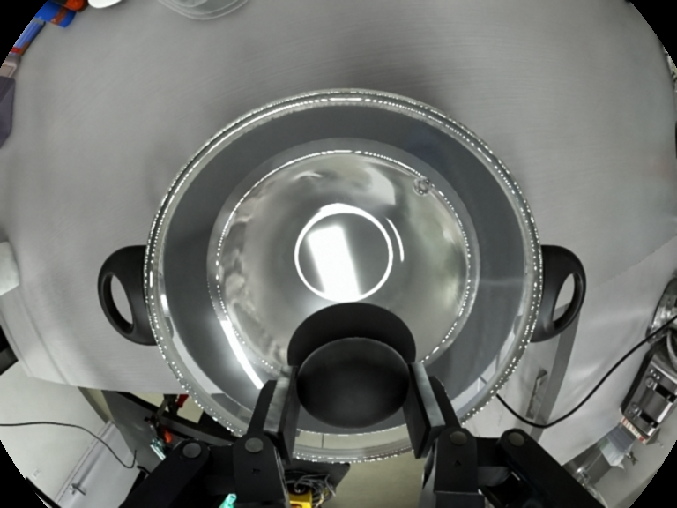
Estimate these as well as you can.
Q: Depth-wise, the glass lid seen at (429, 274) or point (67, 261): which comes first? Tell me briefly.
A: The glass lid seen at (429, 274).
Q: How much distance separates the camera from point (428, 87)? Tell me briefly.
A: About 0.206 m from the camera.
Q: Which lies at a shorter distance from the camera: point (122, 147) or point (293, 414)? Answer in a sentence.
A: The closer one is point (293, 414).
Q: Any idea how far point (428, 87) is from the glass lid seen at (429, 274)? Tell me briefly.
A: Just about 0.196 m.
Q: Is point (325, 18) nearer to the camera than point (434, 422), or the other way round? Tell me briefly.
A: point (434, 422)
